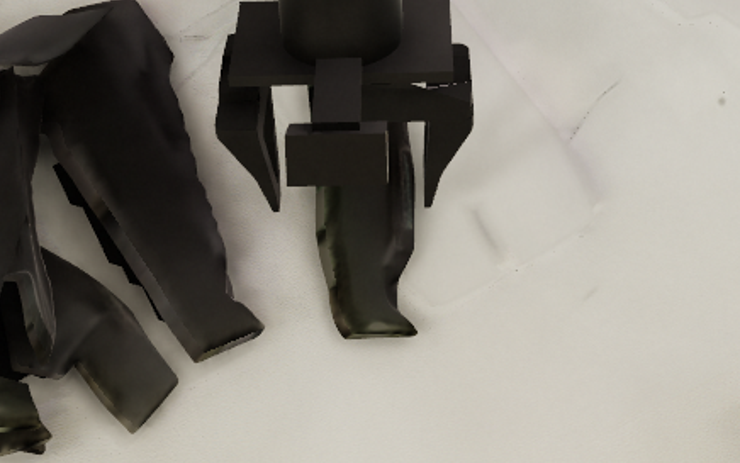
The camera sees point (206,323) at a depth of 0.731 meters.
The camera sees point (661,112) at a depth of 0.777 meters.
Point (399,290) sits 0.751 meters from the camera.
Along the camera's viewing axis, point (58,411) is 0.736 meters out.
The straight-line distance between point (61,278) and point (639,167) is 0.302 meters.
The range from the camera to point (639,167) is 0.768 meters.
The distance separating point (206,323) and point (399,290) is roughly 0.099 meters.
